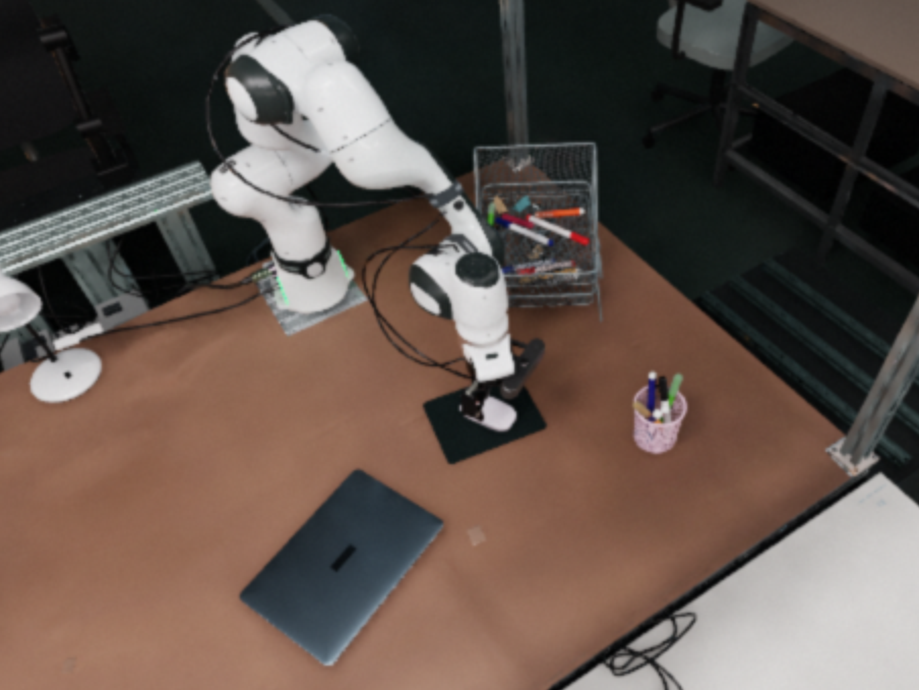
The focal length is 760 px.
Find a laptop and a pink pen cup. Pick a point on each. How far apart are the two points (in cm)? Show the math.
Laptop: pixel (328, 572), depth ~ 130.4 cm
Pink pen cup: pixel (661, 440), depth ~ 140.8 cm
Gap in the image plane ~ 62.8 cm
Depth gap = 140.8 - 130.4 = 10.4 cm
Total distance = sqrt(gap in the image plane**2 + depth gap**2) = sqrt(62.8**2 + 10.4**2) = 63.7 cm
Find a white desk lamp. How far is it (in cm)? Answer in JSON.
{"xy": [70, 381], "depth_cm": 160.4}
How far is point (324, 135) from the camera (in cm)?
113.7
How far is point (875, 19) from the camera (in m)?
2.380
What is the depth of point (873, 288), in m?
2.707
